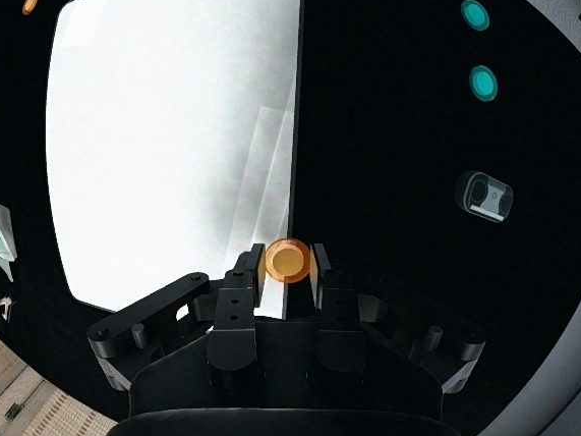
1. The teal token @ (478, 78) — how far ahead of the fingertips along the approach axis? Answer in centimetres. Return JSON.
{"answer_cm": 2.6}
2. In this picture, the teal token @ (478, 78) is left of the gripper or right? Return JSON.
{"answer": "right"}
3. Find how much the teal token @ (478, 78) is above or below the end effector axis, per the wrist camera. Answer in centimetres. Return JSON. Count down as positive.
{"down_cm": -12.7}
